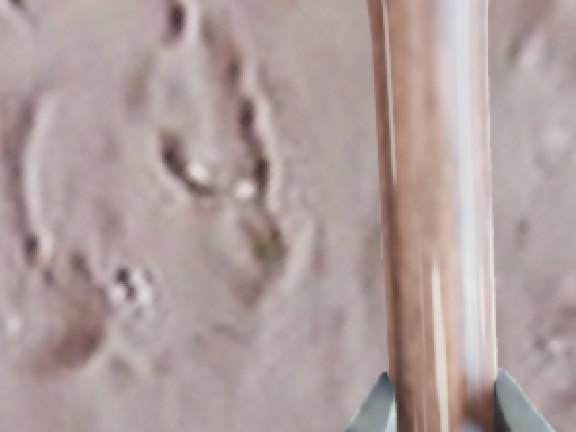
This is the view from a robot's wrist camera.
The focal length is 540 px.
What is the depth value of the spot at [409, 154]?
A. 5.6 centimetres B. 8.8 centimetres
B. 8.8 centimetres
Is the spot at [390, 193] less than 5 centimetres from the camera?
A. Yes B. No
B. No
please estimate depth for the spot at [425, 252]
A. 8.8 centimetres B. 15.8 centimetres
A. 8.8 centimetres
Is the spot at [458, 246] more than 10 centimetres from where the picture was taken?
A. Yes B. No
B. No
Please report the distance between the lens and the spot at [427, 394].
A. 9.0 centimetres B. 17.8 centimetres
A. 9.0 centimetres
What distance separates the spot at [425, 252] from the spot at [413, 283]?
0.6 centimetres
